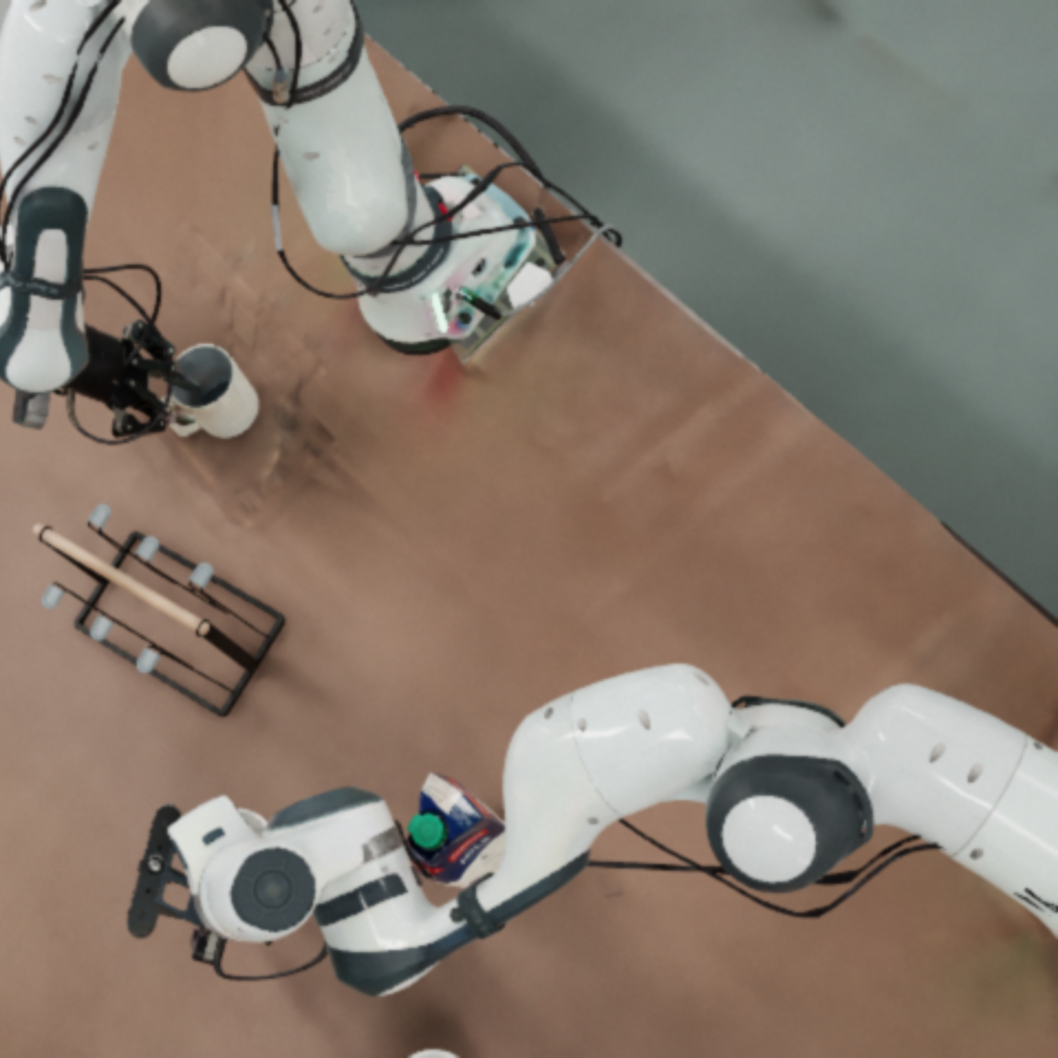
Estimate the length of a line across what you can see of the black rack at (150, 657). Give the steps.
True size: about 29.4 cm
Edges: (33, 529), (257, 669)
Apparent size = sqrt((257 - 33)^2 + (669 - 529)^2) = 264 px
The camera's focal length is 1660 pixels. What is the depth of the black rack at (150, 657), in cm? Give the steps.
Depth = focal length * true size / apparent size = 1660 * 29.4 / 264 = 184.9 cm
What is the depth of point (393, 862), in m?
1.448
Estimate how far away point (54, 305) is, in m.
1.551
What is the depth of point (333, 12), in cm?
144.9
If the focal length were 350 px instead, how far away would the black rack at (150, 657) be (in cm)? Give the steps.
Depth = focal length * true size / apparent size = 350 * 29.4 / 264 = 39.0 cm
